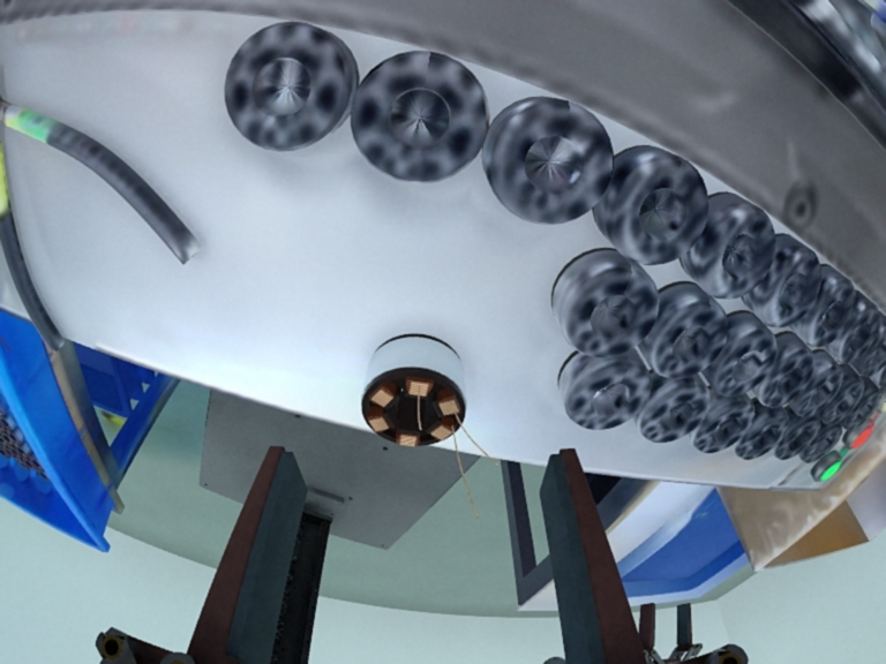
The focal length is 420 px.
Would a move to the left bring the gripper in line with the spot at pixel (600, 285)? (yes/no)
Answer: No.
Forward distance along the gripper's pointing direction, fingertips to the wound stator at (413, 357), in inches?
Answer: It's 0.9 in.
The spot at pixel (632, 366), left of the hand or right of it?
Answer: It's right for the spot at pixel (632, 366).
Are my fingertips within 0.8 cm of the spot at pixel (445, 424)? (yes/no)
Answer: No.
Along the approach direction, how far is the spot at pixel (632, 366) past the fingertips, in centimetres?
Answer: 2.6 cm ahead.
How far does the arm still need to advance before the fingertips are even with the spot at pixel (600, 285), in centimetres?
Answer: 2.5 cm from the fingertips.
